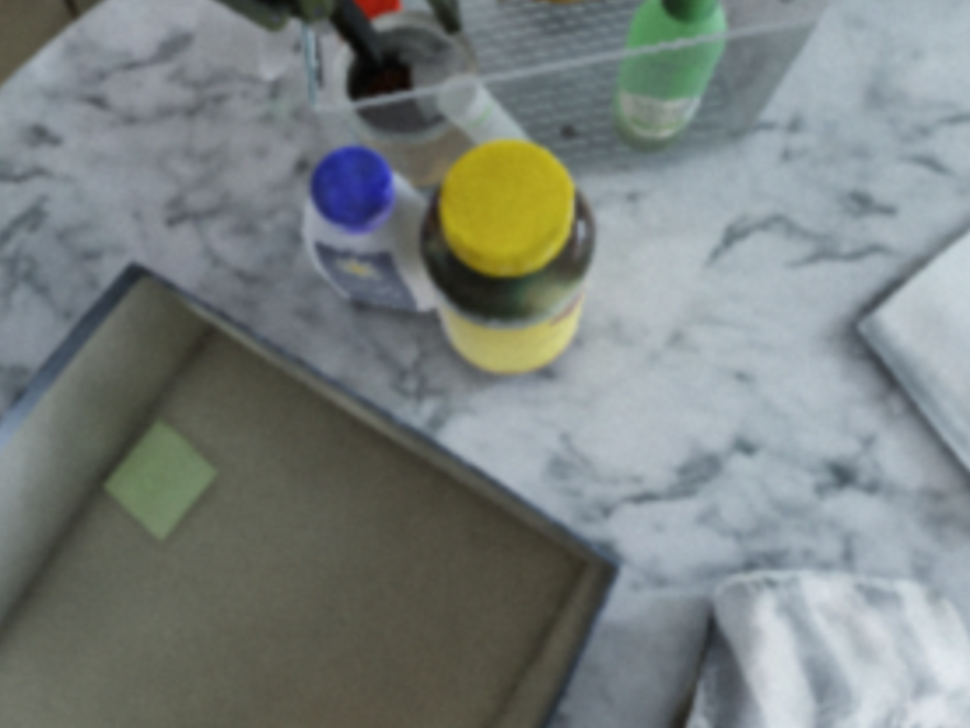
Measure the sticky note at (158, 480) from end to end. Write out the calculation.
Physical size ≈ 5.1 cm
Edges: (131, 514), (189, 444)
Size in the image = sqrt((189 - 131)^2 + (514 - 444)^2) = 91 px
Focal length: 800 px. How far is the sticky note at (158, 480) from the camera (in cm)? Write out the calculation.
Depth = focal length * physical size / size in the image = 800 * 5.1 / 91 = 44.8 cm
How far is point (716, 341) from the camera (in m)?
0.462
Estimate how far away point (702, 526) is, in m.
0.435
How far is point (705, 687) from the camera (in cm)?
36.4
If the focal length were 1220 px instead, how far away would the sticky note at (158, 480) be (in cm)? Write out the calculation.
Depth = focal length * physical size / size in the image = 1220 * 5.1 / 91 = 68.4 cm
